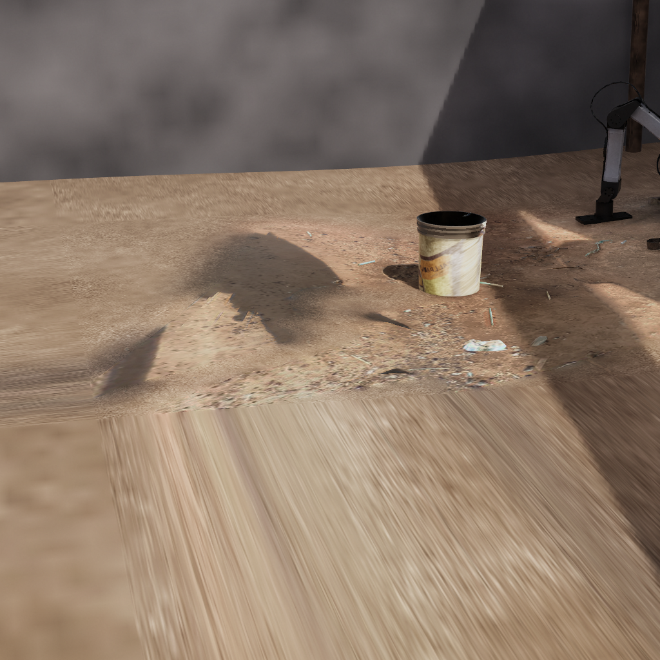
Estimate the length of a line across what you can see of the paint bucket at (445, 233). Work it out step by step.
True size ≈ 19.4 cm
Opposite edges: (418, 253), (481, 253)
Size in pixels = 481 - 418 = 63 px
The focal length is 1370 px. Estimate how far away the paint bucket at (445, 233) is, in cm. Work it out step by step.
Distance = focal length · true size / size in pixels = 1370 · 19.4 / 63 = 421.9 cm
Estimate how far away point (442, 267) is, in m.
4.191
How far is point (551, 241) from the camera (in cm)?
481.8
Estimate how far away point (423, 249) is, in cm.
422.2
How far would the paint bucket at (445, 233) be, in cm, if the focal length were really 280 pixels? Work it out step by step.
Distance = focal length · true size / size in pixels = 280 · 19.4 / 63 = 86.2 cm
